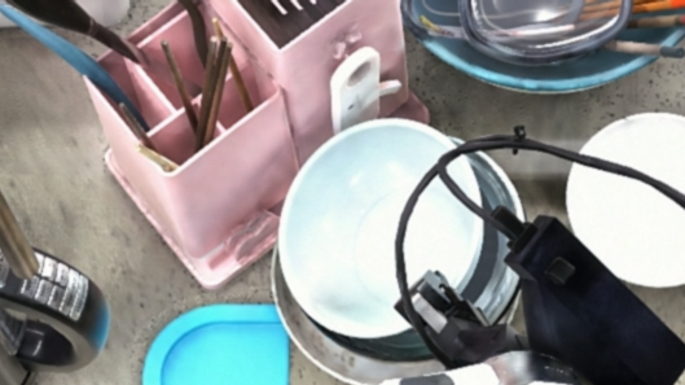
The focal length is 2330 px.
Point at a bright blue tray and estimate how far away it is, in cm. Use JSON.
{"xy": [222, 350], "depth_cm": 166.1}
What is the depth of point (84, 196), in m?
1.697
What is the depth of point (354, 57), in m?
1.538
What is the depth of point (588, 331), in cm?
137.0
